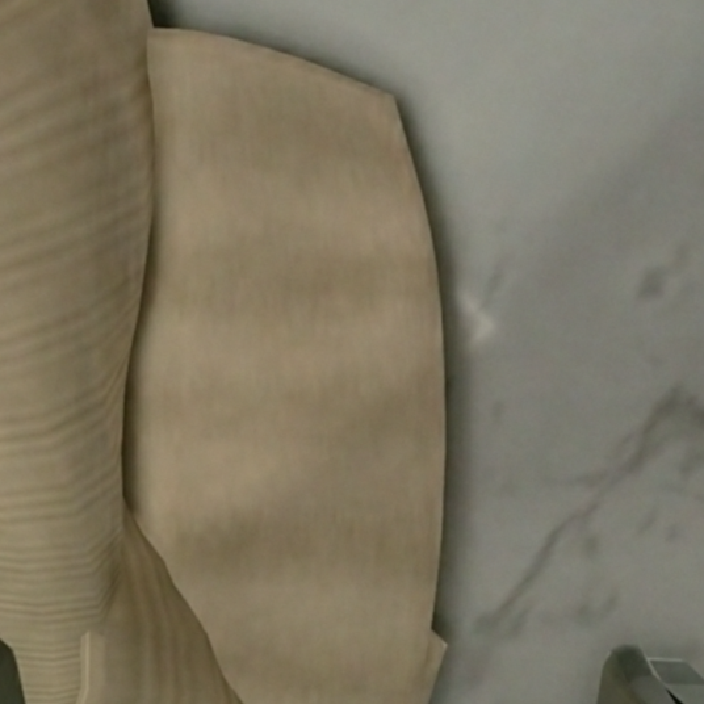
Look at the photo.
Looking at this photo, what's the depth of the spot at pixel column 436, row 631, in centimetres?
13.5
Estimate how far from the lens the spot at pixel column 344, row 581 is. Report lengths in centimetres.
13.1
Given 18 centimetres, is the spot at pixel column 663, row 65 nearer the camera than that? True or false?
true
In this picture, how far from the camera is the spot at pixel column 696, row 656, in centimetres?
13.4
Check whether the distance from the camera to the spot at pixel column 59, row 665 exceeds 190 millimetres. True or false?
false
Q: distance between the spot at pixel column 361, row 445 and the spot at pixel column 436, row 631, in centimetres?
2.0
